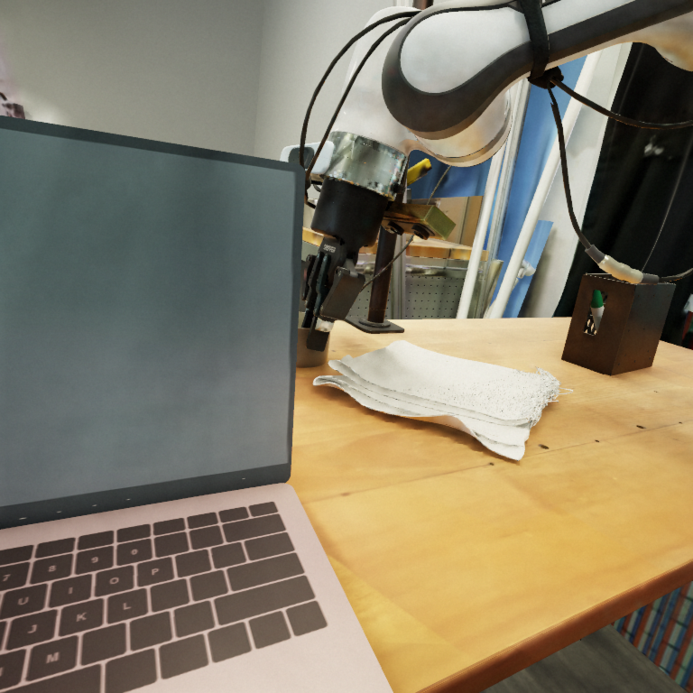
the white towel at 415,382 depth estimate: 57.6 centimetres
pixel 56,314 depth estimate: 26.4 centimetres
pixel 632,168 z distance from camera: 123.0 centimetres
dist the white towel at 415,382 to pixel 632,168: 101.0 centimetres
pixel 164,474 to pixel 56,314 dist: 10.8 centimetres
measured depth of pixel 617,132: 125.4 centimetres
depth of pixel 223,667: 21.1 centimetres
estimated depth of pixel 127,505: 29.4 centimetres
